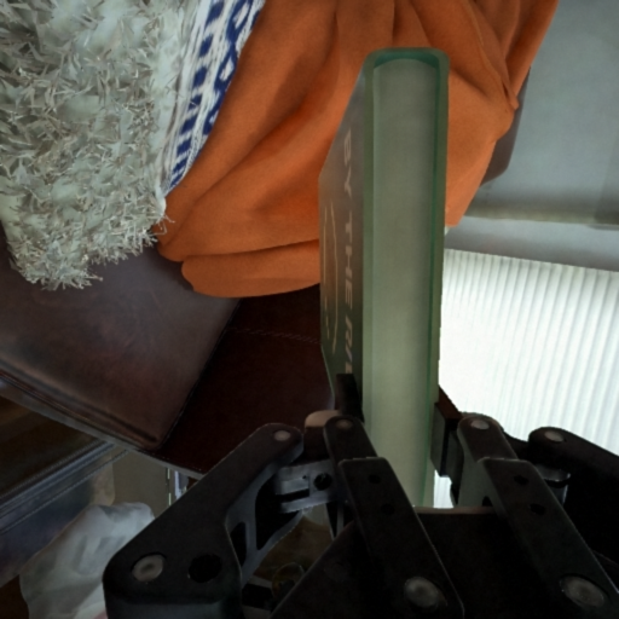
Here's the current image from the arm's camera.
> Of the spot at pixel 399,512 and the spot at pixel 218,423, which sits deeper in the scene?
My answer is the spot at pixel 218,423.
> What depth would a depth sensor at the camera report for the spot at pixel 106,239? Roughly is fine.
The camera is 0.33 m from the spot at pixel 106,239.
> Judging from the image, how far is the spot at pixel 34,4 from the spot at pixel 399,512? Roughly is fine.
Roughly 0.24 m in a straight line.
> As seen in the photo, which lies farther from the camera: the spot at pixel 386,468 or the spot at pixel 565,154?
The farther one is the spot at pixel 565,154.
